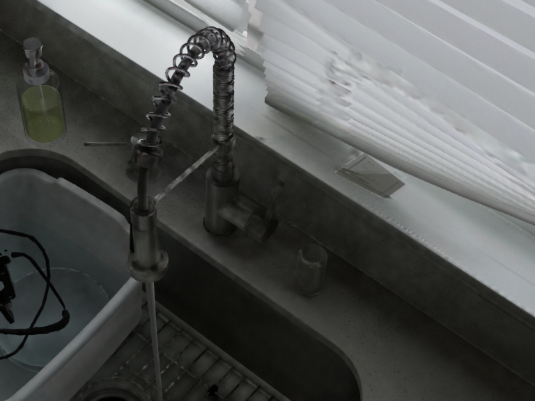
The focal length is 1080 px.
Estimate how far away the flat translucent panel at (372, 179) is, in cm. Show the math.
Physical size ≈ 7.4 cm
Edges: (349, 162), (391, 194)
Size in pixels = √((391 − 349)² + (194 − 162)²) = 53 px
Depth = focal length × physical size / size in pixels = 1080 × 7.4 / 53 = 150.8 cm
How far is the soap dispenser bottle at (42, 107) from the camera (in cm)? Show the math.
Physical size ≈ 6.4 cm
Edges: (21, 111), (63, 105)
Size in pixels = √((63 − 21)² + (111 − 105)²) = 42 px
Depth = focal length × physical size / size in pixels = 1080 × 6.4 / 42 = 164.6 cm
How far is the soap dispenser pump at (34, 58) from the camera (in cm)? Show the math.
Physical size ≈ 7.3 cm
Edges: (34, 37), (36, 84)
Size in pixels = √((36 − 34)² + (84 − 37)²) = 47 px
Depth = focal length × physical size / size in pixels = 1080 × 7.3 / 47 = 167.7 cm
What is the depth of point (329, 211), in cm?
154.3
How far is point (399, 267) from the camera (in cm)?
151.3
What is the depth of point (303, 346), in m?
1.560
